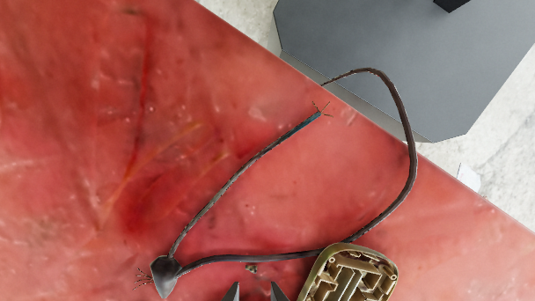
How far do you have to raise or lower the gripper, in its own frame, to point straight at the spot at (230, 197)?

Up 6.7 cm

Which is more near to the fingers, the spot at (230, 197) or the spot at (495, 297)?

The spot at (230, 197)

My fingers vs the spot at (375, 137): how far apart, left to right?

Right 8.2 cm

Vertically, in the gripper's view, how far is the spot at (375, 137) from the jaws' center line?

Up 11.0 cm

